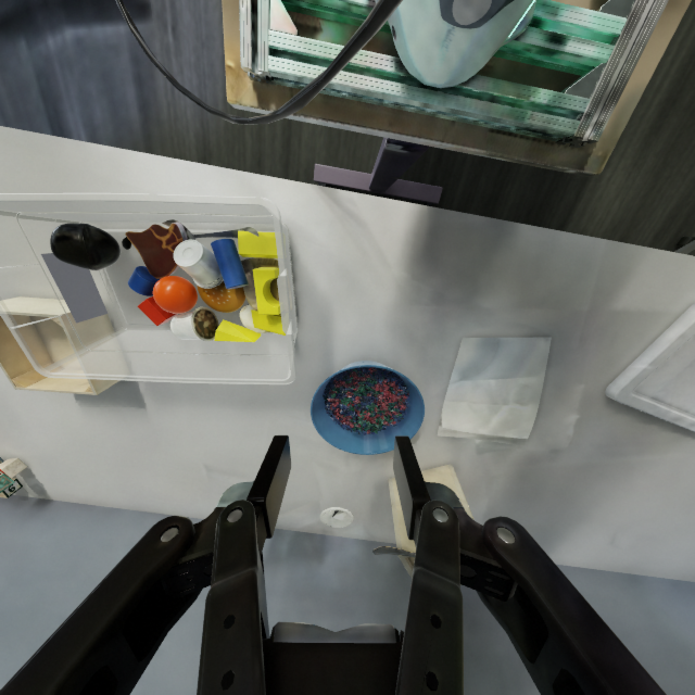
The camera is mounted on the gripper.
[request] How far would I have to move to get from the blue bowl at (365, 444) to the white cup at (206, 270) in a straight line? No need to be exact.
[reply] Somewhere around 14in.
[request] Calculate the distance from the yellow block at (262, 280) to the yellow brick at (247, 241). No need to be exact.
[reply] Estimated: 2in.
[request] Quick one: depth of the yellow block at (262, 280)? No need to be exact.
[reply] Approximately 13in.
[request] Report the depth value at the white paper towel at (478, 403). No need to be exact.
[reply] Around 17in.
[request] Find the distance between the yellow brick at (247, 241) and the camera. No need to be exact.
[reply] Estimated at 12in.
